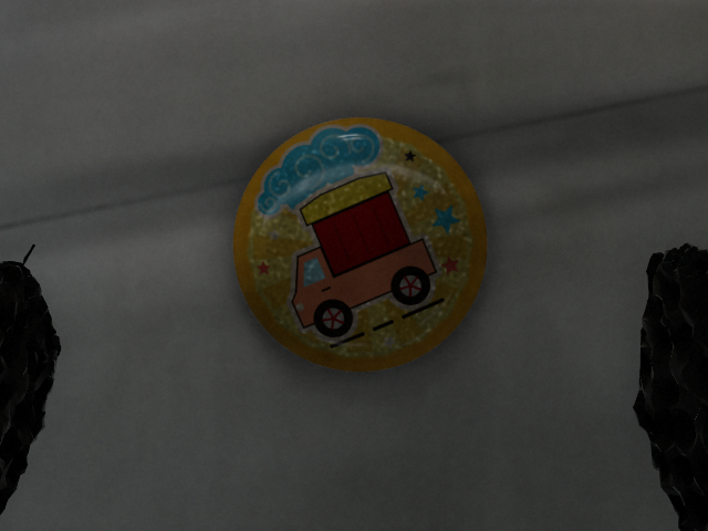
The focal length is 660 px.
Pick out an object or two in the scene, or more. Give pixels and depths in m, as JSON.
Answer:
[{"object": "round yellow cartoon badge", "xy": [315, 219], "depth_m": 0.108}]

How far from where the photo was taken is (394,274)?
108 mm

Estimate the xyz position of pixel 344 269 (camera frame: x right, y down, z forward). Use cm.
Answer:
(-0.2, 0.1, 10.8)

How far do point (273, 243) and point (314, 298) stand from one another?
0.011 metres

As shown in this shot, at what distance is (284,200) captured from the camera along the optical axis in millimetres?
108

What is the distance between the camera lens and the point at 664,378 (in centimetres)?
7.2

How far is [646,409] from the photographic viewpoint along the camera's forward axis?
0.247 ft

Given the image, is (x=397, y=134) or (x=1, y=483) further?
(x=397, y=134)

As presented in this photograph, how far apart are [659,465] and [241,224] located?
0.232 ft

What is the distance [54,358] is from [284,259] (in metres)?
0.040

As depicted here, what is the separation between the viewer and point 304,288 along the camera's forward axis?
0.109 meters

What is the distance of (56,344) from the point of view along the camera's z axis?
7.9cm

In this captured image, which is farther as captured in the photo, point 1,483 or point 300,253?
point 300,253

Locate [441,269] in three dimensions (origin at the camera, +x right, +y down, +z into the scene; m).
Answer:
(0.014, 0.001, 0.109)

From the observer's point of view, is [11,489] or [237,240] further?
[237,240]

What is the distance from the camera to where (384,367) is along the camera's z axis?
113 millimetres

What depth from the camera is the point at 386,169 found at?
0.107 metres
